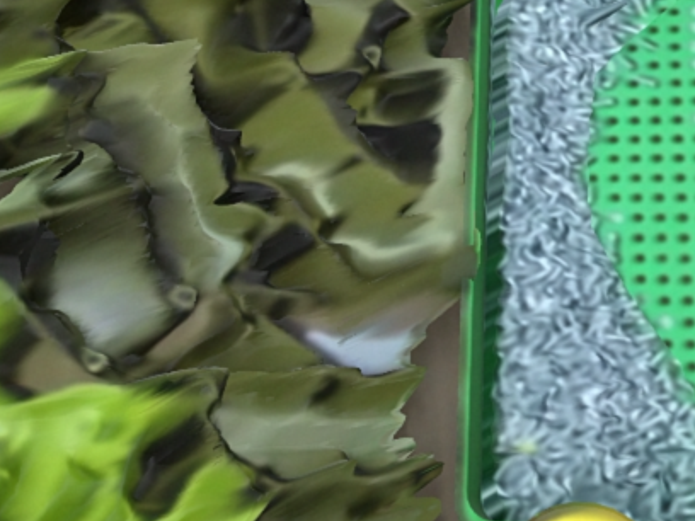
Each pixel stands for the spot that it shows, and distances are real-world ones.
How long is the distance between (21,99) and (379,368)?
0.486 ft

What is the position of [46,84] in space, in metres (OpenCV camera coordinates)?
(-0.099, -0.058, 0.412)

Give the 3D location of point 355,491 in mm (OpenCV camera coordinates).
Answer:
(2, 67, 375)

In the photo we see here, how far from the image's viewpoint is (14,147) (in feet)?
1.374

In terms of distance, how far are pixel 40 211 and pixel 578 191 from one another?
0.570 feet

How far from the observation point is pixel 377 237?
0.402 metres

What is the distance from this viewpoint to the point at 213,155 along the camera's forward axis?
0.404m

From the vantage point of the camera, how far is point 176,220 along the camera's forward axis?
0.401m

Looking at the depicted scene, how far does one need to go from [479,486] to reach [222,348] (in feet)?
0.311

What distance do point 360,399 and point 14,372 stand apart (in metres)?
0.114

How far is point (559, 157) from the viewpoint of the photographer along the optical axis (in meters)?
0.408

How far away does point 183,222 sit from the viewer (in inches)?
15.78

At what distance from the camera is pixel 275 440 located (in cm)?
38.3

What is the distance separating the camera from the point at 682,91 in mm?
415

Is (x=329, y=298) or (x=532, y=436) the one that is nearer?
(x=532, y=436)

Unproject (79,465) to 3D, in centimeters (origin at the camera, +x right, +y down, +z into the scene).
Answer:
(-8.2, 6.3, 39.3)

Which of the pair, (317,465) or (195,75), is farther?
(195,75)

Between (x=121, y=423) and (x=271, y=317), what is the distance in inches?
2.25

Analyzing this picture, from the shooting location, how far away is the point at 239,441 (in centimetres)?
38.3

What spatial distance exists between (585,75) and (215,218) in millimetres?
132
